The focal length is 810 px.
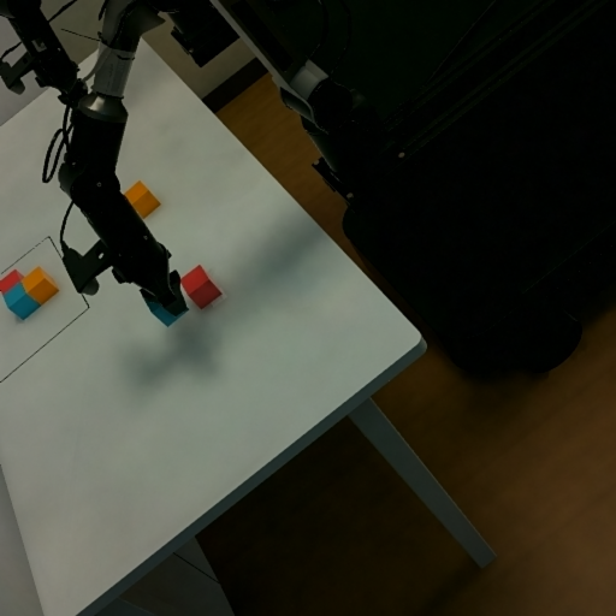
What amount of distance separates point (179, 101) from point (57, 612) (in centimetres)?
95.7

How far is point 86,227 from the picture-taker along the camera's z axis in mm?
1472

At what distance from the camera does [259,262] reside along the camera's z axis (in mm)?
1225

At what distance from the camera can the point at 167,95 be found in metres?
1.602

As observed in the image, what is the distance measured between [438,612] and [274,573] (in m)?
0.381

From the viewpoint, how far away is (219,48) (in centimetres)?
160.2

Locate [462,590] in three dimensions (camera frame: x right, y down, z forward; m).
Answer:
(0.301, 0.549, 1.580)

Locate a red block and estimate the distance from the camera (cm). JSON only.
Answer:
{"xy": [193, 280], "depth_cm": 120.5}

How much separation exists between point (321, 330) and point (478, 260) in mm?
735

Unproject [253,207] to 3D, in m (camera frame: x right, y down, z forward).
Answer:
(-0.088, -0.161, 1.302)

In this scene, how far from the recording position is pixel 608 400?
1.665 meters

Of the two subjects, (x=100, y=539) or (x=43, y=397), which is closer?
(x=100, y=539)

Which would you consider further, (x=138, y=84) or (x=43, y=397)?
(x=138, y=84)

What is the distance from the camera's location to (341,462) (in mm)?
1856

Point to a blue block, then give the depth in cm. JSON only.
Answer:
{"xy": [165, 315], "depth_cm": 112.4}

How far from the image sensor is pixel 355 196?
3.805ft

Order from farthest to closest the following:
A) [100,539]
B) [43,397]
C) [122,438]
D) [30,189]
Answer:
[30,189]
[43,397]
[122,438]
[100,539]

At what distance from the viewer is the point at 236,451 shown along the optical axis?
1048 mm

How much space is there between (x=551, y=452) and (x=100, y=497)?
0.955m
